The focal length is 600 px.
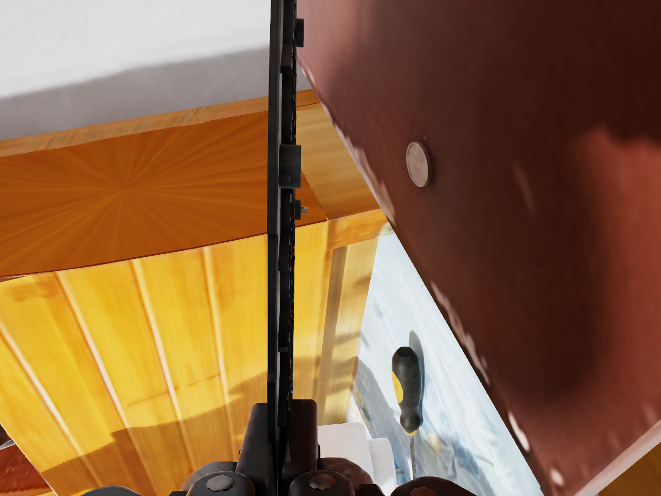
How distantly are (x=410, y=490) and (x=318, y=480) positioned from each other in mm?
17

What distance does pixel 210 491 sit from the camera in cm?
11.1

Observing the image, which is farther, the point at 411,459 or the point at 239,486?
the point at 411,459

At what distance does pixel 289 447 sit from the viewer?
130 mm

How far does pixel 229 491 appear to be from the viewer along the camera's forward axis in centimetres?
11.1

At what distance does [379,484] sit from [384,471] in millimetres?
16

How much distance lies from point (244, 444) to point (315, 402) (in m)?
0.025

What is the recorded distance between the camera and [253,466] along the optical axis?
12.4 centimetres

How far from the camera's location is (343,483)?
0.113m

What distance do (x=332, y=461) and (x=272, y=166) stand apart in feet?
0.205

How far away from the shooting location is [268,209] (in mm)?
115

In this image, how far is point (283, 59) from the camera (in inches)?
4.68

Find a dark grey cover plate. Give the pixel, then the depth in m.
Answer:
(279, 91), 0.115 m

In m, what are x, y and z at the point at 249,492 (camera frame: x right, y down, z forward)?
(-0.015, 0.045, 0.111)

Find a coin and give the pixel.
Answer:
[416, 161]

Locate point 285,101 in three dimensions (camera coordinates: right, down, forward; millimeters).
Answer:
(-9, -31, 127)

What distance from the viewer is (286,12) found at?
0.128 meters

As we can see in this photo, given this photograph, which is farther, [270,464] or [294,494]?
[270,464]

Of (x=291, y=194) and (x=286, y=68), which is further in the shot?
(x=291, y=194)
